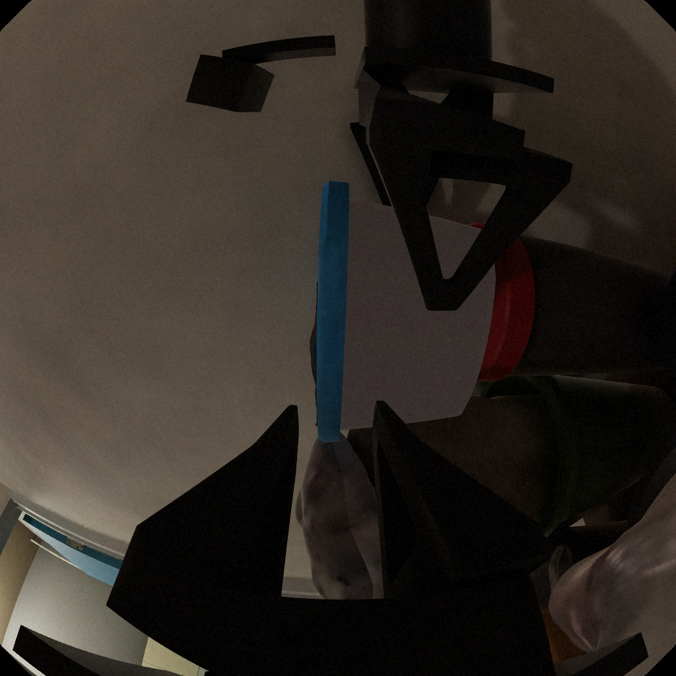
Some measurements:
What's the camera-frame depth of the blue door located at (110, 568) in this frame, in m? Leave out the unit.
0.721
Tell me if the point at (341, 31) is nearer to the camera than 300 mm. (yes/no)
Yes
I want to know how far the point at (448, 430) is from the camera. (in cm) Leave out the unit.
21.3
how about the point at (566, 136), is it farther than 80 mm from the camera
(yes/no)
Yes
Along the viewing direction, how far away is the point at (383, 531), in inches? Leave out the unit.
3.3
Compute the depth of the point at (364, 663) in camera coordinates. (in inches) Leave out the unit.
1.0
